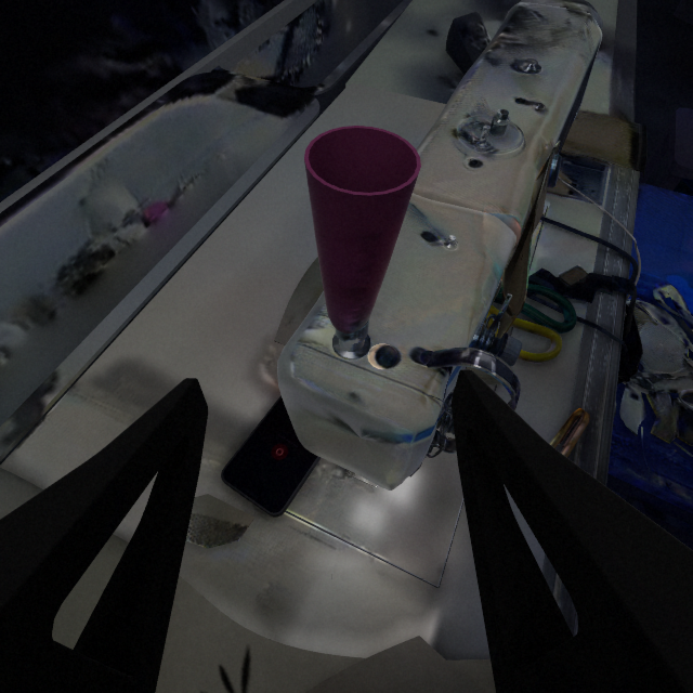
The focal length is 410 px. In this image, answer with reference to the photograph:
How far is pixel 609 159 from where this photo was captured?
2.293ft

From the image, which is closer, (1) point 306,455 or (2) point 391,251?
(2) point 391,251

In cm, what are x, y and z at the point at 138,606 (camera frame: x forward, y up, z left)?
(8.9, -5.6, 4.5)

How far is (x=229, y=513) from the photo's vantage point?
1.276ft

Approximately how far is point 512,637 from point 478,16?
1.12 m

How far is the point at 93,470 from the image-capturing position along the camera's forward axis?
73 mm

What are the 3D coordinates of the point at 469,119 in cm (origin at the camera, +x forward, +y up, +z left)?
(33.3, 18.4, -9.9)

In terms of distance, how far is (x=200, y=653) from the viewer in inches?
13.03

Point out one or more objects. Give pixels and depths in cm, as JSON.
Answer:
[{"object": "pink cone", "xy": [354, 250], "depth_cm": 14.0}]

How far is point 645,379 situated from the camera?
72.5 centimetres

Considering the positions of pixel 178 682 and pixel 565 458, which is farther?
pixel 178 682

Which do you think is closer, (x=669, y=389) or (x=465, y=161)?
(x=465, y=161)

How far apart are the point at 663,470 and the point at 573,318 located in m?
0.35

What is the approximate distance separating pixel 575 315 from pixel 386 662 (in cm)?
42.2

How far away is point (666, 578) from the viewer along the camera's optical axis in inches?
1.98

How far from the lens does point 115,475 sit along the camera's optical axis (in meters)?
0.07

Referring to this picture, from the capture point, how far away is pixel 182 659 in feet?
1.08

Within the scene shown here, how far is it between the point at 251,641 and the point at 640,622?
1.229 feet
